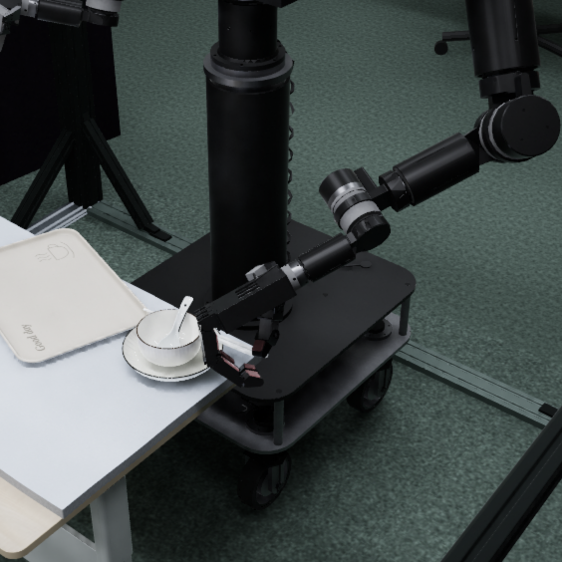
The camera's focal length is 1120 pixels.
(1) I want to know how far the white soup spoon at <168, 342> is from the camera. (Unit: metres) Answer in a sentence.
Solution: Its depth is about 2.00 m.
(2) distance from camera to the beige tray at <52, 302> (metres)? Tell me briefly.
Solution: 2.15 m from the camera.
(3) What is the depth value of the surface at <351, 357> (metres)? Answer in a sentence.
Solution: I'd say 2.64 m.
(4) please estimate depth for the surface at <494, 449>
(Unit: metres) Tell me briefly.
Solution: Approximately 2.76 m.
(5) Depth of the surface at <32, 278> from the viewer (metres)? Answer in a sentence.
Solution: The depth is 2.21 m.
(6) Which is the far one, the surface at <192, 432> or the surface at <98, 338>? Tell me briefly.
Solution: The surface at <192, 432>, I'd say.
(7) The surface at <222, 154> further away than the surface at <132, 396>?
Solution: Yes.
